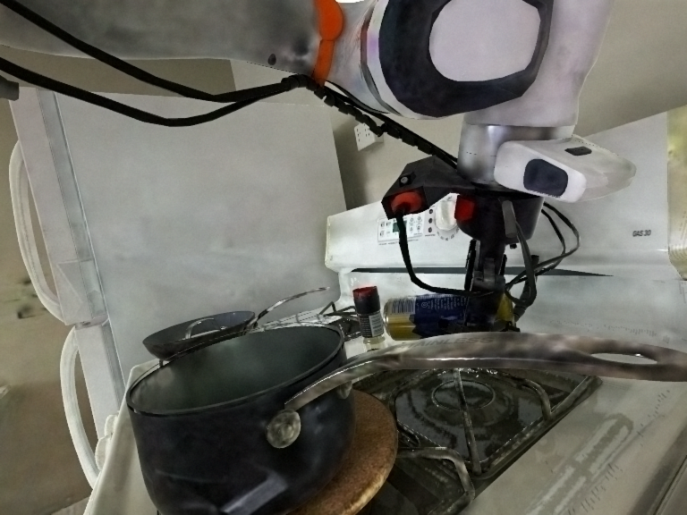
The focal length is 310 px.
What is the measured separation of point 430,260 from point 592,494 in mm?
402

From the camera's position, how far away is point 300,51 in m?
0.28

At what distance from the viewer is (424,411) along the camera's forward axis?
1.277ft

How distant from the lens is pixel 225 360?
322mm

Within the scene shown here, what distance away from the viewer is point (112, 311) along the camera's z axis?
0.70m

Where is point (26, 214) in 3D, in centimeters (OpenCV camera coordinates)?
(-67.5, -9.2, 66.9)

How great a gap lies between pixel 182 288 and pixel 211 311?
3.64 inches

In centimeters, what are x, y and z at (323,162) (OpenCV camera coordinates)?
(-6.3, -30.0, 98.8)

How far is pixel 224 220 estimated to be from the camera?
833mm

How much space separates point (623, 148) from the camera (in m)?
0.35

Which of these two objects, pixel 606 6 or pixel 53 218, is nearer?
pixel 606 6

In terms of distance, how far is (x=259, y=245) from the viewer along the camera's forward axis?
2.880 feet

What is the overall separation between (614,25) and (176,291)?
991mm

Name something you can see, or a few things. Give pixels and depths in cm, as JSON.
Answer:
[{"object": "grate", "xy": [580, 387], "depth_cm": 33.5}, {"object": "small bottle", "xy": [368, 323], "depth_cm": 48.6}, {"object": "dark grey saucepan", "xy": [204, 443], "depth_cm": 17.5}, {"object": "white appliance", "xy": [60, 233], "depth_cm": 66.2}]

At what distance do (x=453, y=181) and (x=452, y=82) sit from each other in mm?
118

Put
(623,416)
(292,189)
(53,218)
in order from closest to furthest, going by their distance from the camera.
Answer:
(623,416)
(53,218)
(292,189)

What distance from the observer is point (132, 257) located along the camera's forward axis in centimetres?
72.8

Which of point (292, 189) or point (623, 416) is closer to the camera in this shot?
point (623, 416)
